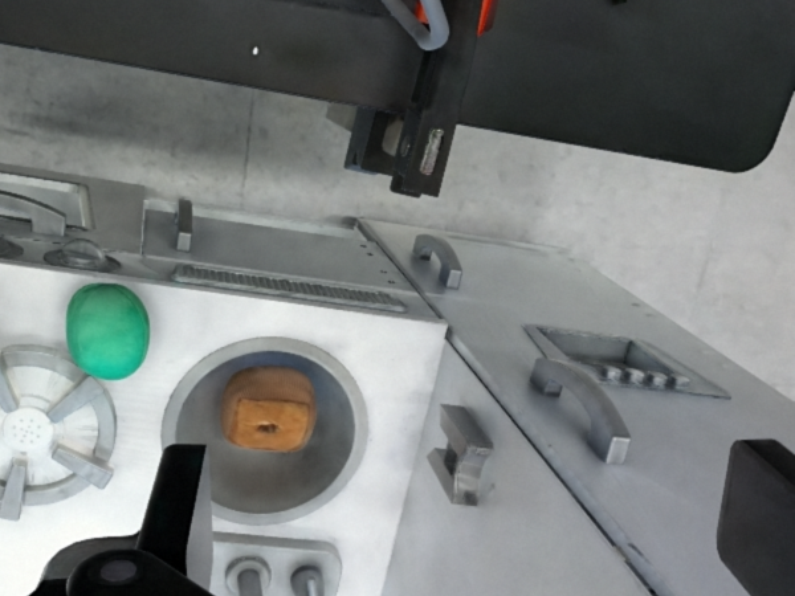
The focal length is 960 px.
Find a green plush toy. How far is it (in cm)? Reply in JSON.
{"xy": [119, 339], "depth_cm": 65.9}
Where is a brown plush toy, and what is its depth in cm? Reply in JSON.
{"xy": [256, 423], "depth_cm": 76.2}
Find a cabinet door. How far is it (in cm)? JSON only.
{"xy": [353, 258], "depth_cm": 91.0}
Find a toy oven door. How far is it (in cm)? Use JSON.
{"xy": [56, 216], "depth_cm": 79.0}
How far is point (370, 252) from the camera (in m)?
0.949
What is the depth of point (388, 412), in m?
0.769
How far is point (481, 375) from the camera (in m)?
0.675
